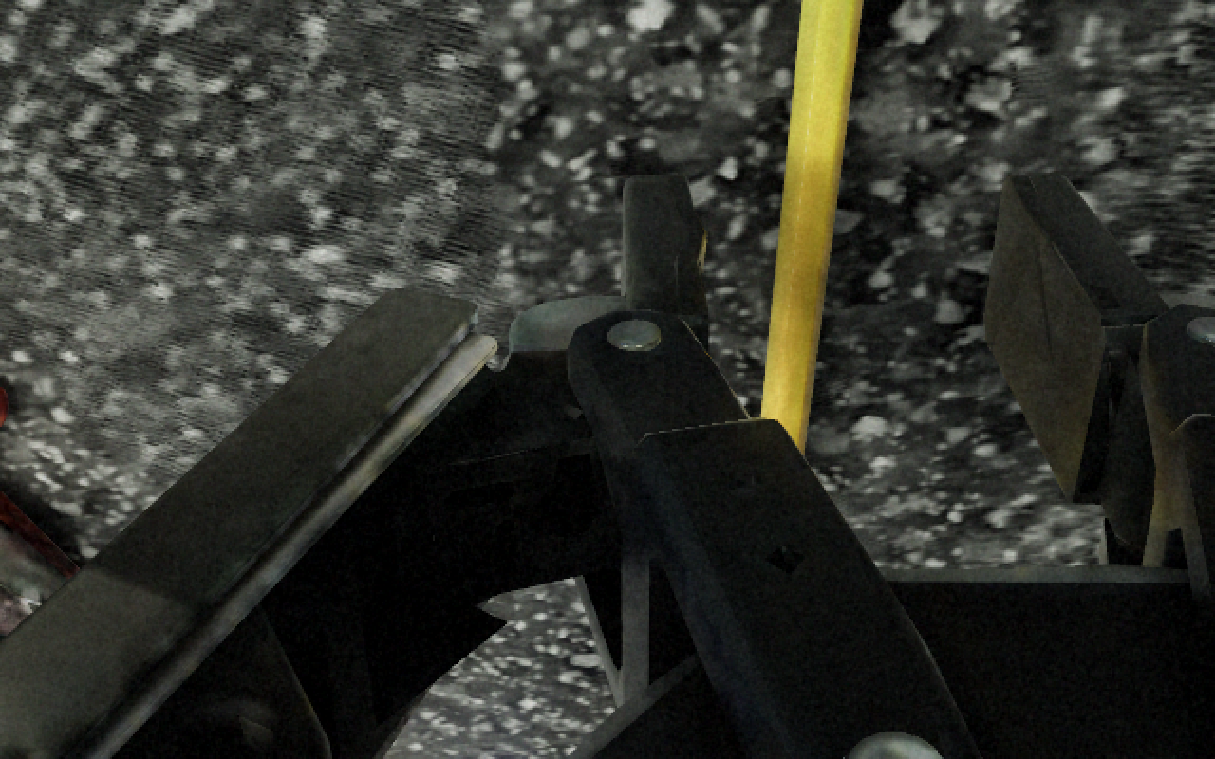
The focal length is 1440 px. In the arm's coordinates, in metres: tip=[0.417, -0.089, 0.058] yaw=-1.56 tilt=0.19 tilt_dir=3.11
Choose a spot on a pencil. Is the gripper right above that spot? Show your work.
Pencil: at (803, 266)
Going straight down, the gripper lands at: (818, 152)
Offset right in the picture ≈ 0.000 m
Offset up in the picture ≈ -0.019 m
Picture right, in the arm's axes = (cos(yaw), sin(yaw)) = (cos(-1.56), sin(-1.56)) = (0.011, -1.000)
Picture up, in the arm's axes = (-sin(yaw), cos(yaw)) = (1.000, 0.011)
Move = offset right * picture right + offset up * picture up = 0.000 * (0.011, -1.000) + (-0.019) * (1.000, 0.011) = (-0.019, 0.000) m
New position = tip + move = (0.417, -0.089) + (-0.019, 0.000) = (0.398, -0.089) m
Distance to move = sqrt((-0.019)^2 + 0.000^2) = 0.019 m
Lined up (within 0.02 m)? 0.019 < 0.02, so yes
